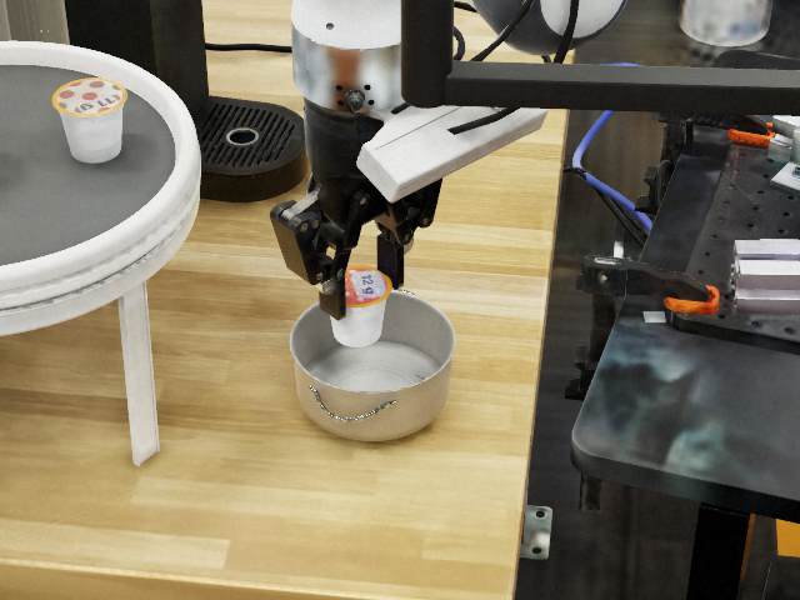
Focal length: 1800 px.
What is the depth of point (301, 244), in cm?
119.8
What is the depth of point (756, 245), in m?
1.388
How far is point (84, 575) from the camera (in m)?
1.206
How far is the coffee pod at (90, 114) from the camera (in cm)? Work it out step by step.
Actual span: about 6.1 cm
Edges: (90, 77), (90, 163)
Span in pixels = 163 - 77 = 86 px
Distance from the camera = focal length * actual span / span in pixels = 1800 * 6.1 / 86 = 127.7 cm
